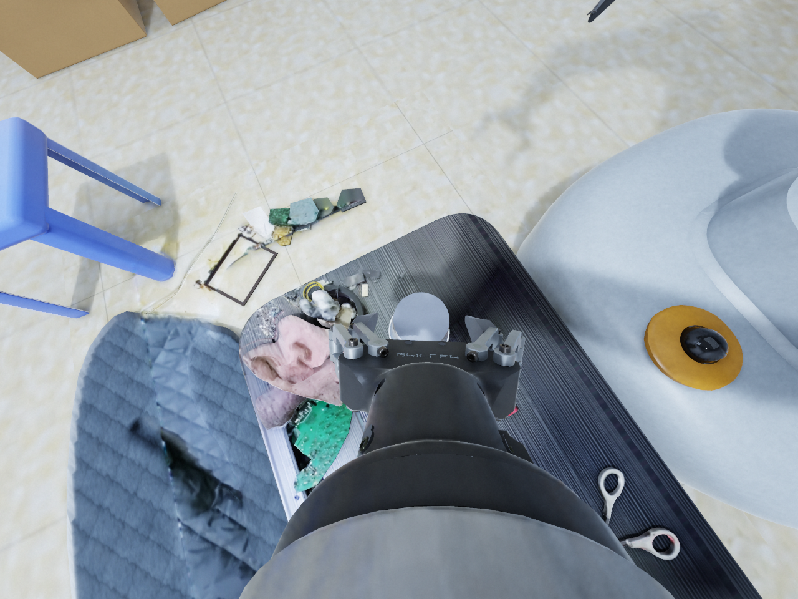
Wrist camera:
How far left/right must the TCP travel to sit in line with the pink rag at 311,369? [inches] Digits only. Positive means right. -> -4.9
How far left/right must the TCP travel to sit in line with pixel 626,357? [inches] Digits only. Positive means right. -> 10.3
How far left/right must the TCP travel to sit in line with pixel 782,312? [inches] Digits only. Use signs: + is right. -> 15.3
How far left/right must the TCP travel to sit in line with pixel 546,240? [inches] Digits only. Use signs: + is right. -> 8.1
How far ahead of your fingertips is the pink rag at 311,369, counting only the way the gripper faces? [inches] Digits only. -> 0.4
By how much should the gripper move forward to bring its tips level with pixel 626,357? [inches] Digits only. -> 2.4
